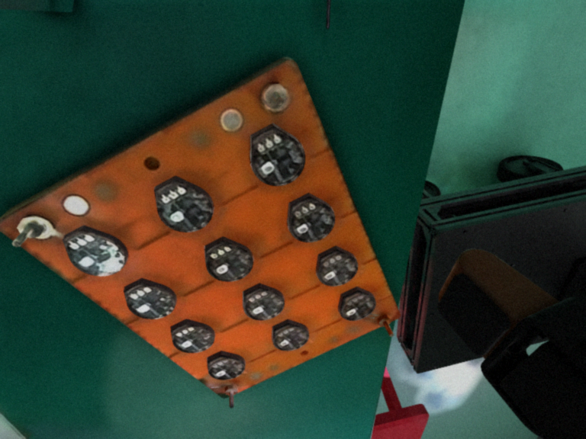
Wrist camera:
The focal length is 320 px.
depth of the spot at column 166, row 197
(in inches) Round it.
~6 inches
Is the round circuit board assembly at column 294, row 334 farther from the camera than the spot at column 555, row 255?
nope
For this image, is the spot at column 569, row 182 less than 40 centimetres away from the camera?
nope
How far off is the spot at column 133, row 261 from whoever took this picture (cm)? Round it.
~17 centimetres
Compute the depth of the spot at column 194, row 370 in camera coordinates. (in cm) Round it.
~22 centimetres
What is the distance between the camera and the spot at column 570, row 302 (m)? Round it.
~0.09 metres
